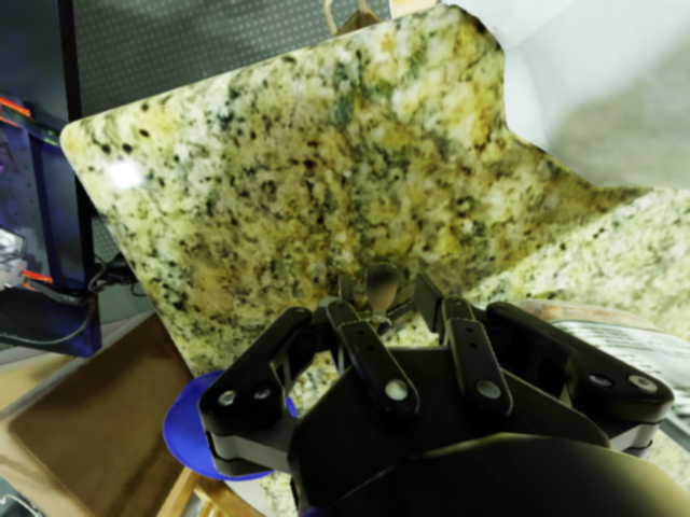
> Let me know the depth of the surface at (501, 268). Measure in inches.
7.6 in
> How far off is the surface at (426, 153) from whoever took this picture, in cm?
16.6 cm
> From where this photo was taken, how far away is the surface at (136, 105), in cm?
15.9 cm
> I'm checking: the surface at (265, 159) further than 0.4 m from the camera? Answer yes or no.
no
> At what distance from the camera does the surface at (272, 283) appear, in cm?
19.6 cm
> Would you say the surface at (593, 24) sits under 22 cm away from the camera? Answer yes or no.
yes
